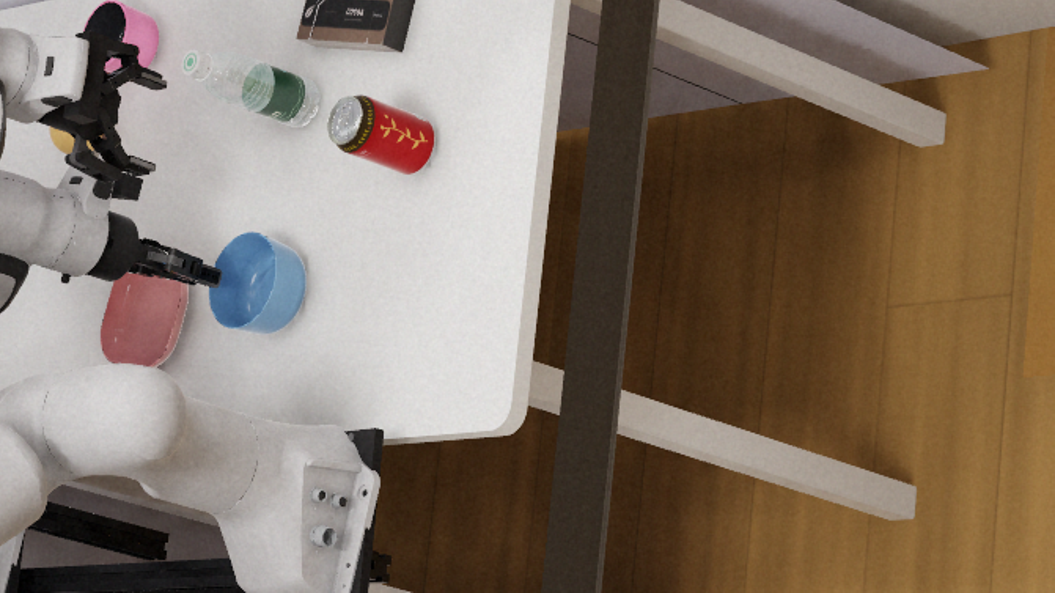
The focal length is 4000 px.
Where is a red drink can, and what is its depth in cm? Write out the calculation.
Position in the image: (362, 126)
Edges: (330, 114), (432, 153)
Apparent size = √((432 − 330)² + (153 − 114)²) = 109 px
Real size ≈ 12.0 cm
Depth = focal length × real size / apparent size = 4000 × 12.0 / 109 = 440.4 cm
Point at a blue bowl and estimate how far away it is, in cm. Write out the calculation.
Position in the image: (252, 283)
Edges: (249, 331), (268, 237)
Apparent size = √((268 − 249)² + (331 − 237)²) = 96 px
Real size ≈ 10.7 cm
Depth = focal length × real size / apparent size = 4000 × 10.7 / 96 = 445.8 cm
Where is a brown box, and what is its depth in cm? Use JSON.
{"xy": [343, 14], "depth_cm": 450.6}
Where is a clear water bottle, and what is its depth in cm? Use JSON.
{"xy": [239, 85], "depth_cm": 447.0}
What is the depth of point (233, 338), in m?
4.549
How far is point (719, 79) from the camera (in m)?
4.994
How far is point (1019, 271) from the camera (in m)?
4.697
